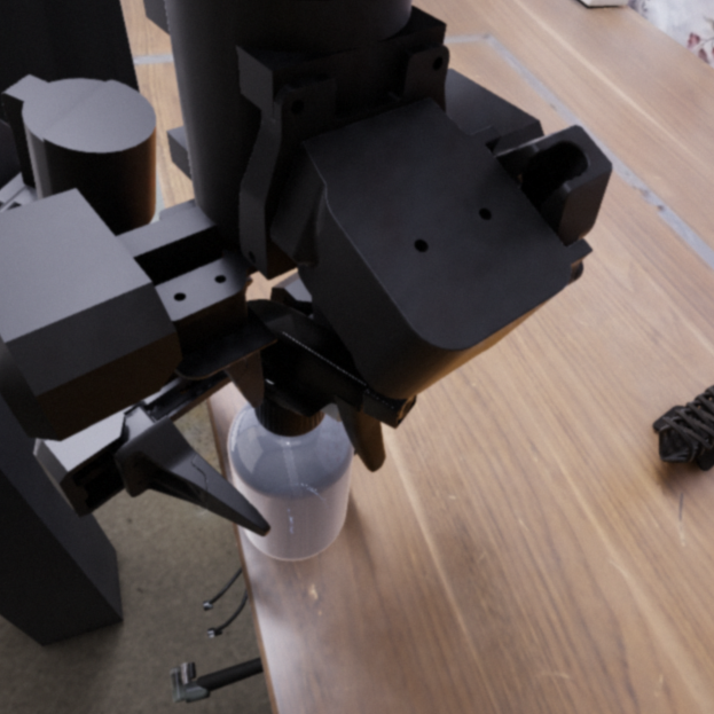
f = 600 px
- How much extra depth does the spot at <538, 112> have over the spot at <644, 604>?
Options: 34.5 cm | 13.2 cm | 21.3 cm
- 34.5 cm
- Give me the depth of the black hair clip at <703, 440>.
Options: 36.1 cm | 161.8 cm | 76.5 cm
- 36.1 cm
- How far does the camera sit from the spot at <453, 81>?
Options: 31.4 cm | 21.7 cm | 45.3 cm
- 21.7 cm
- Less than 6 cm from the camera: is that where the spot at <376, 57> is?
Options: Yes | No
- No
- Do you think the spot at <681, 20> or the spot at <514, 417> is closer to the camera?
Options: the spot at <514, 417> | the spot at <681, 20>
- the spot at <514, 417>
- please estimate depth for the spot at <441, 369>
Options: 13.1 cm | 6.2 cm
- 13.1 cm
